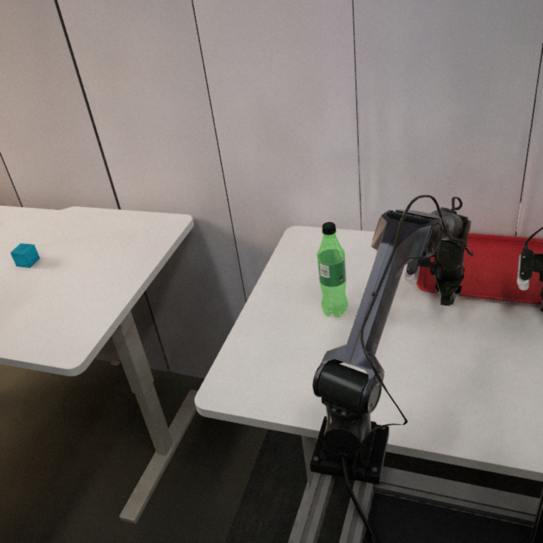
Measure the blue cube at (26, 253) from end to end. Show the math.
Physical size ≈ 6.8 cm
Edges: (14, 261), (36, 249)
Size in pixels = √((36 - 14)² + (261 - 249)²) = 25 px
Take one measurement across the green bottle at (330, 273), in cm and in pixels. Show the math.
Physical size ≈ 5.9 cm
Edges: (318, 274), (345, 272)
Size in pixels = √((345 - 318)² + (274 - 272)²) = 27 px
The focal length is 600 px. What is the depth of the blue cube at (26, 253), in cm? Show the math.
Depth = focal length × physical size / size in pixels = 600 × 6.8 / 25 = 163.2 cm
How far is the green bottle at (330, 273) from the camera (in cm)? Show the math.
Depth = focal length × physical size / size in pixels = 600 × 5.9 / 27 = 131.1 cm
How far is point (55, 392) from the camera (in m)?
2.378
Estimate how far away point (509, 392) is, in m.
1.175
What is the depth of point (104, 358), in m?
2.476
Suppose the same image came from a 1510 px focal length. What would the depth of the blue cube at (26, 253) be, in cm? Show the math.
Depth = focal length × physical size / size in pixels = 1510 × 6.8 / 25 = 410.7 cm
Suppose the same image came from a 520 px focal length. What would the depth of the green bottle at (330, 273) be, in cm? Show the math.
Depth = focal length × physical size / size in pixels = 520 × 5.9 / 27 = 113.6 cm
